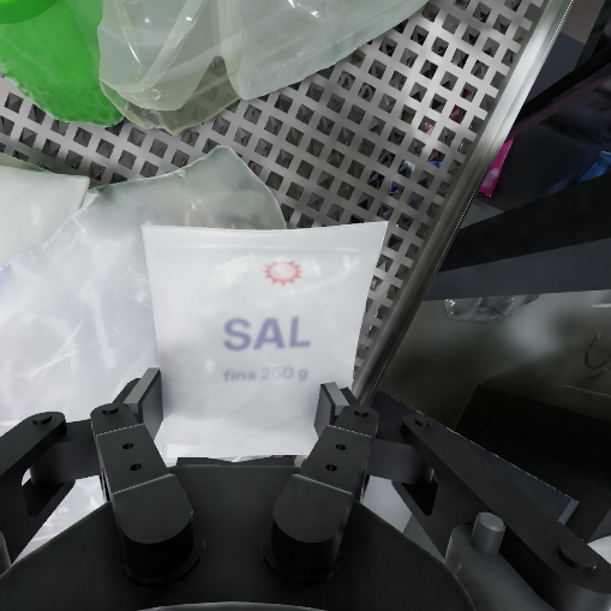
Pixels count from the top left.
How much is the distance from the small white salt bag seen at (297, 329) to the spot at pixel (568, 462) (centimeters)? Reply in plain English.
As the crow flies, the small white salt bag seen at (297, 329) to the spot at pixel (568, 462) is 116.9 centimeters.
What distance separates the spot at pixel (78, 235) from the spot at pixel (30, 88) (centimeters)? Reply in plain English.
The vector from the spot at pixel (78, 235) to the spot at pixel (30, 88) has a length of 10.5 centimeters.
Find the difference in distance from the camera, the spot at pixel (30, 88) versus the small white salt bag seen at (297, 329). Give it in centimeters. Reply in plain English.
The camera's distance to the spot at pixel (30, 88) is greater than its distance to the small white salt bag seen at (297, 329) by 9.8 centimeters.
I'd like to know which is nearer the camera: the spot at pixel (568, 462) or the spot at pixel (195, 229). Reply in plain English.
In the depth comparison of the spot at pixel (568, 462) and the spot at pixel (195, 229), the closer one is the spot at pixel (195, 229).
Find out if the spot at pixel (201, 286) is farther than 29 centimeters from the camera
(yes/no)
No.
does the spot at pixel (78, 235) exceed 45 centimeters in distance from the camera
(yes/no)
No.
